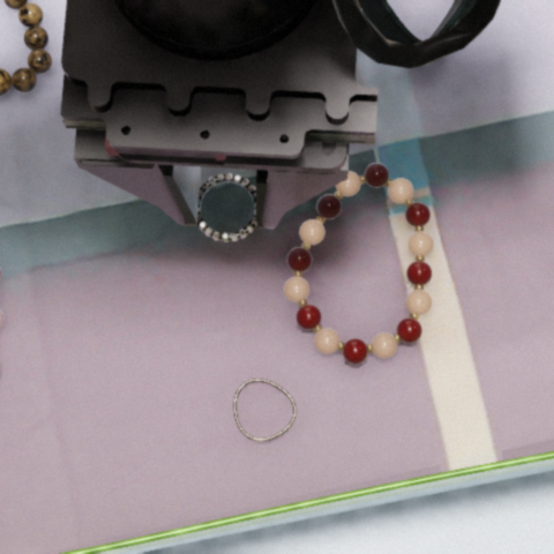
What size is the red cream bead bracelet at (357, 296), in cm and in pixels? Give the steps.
Physical size: about 6.2 cm
Opposite edges: (355, 363), (362, 175)
Size in the image = sqrt((362 - 355)^2 + (363 - 175)^2) = 188 px
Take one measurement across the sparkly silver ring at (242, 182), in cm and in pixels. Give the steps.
Physical size: about 2.1 cm
Opposite edges: (225, 174), (227, 240)
Size in the image = sqrt((227 - 225)^2 + (240 - 174)^2) = 66 px
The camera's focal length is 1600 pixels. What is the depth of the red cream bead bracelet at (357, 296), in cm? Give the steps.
Distance from the camera = focal length * physical size / size in the image = 1600 * 6.2 / 188 = 52.8 cm
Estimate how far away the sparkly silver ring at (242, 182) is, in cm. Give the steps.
Distance from the camera = focal length * physical size / size in the image = 1600 * 2.1 / 66 = 50.9 cm
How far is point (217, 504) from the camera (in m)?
0.508
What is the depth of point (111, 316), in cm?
51.9
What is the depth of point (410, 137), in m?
0.529
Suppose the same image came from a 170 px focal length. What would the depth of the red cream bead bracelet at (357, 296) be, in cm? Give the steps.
Distance from the camera = focal length * physical size / size in the image = 170 * 6.2 / 188 = 5.6 cm
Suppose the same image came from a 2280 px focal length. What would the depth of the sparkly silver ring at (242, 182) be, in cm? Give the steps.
Distance from the camera = focal length * physical size / size in the image = 2280 * 2.1 / 66 = 72.5 cm
